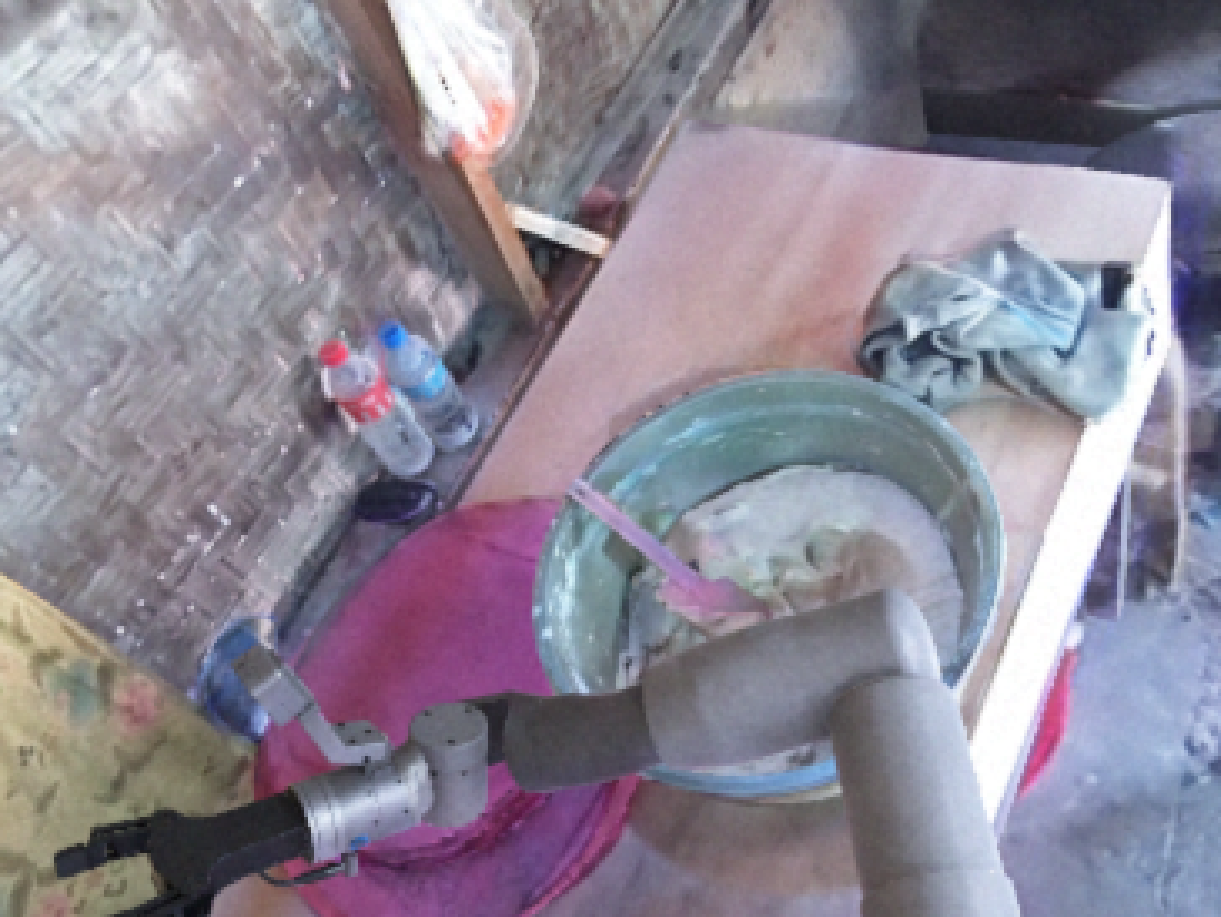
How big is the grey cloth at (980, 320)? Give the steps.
True size ≈ 29.7 cm
Opposite edges: (866, 301), (1150, 350)
Size in the image = √((1150 - 866)² + (350 - 301)²) = 288 px
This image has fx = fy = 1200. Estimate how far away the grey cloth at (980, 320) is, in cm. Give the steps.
Depth = focal length × true size / size in the image = 1200 × 29.7 / 288 = 123.8 cm
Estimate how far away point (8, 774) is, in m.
1.087
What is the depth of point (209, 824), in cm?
80.6
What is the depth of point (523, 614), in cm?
128.9
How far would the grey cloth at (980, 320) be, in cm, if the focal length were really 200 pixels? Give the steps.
Depth = focal length × true size / size in the image = 200 × 29.7 / 288 = 20.6 cm
